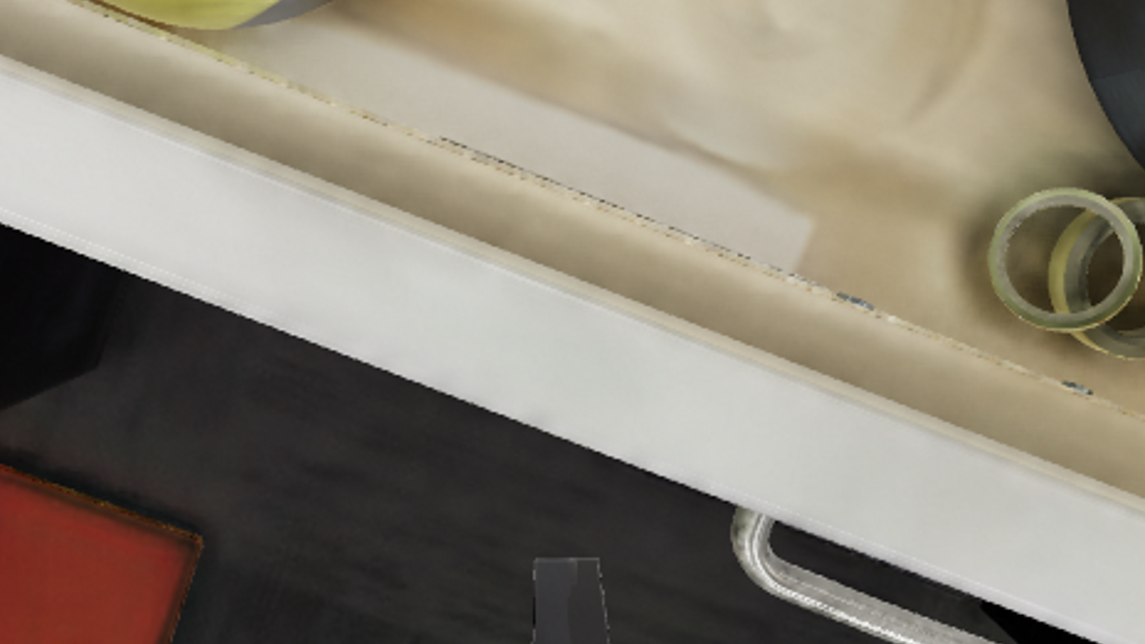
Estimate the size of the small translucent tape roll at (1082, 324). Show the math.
Actual size ≈ 3.1 cm
Opposite edges: (1066, 188), (1066, 330)
Size in the image = 330 − 188 = 142 px
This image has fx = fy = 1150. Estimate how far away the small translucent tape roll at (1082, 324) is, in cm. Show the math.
Distance = focal length × actual size / size in the image = 1150 × 3.1 / 142 = 25.1 cm
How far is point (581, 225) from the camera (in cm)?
17.7
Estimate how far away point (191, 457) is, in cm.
98.5
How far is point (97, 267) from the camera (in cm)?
83.2
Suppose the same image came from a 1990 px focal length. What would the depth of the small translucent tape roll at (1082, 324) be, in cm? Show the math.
Distance = focal length × actual size / size in the image = 1990 × 3.1 / 142 = 43.4 cm
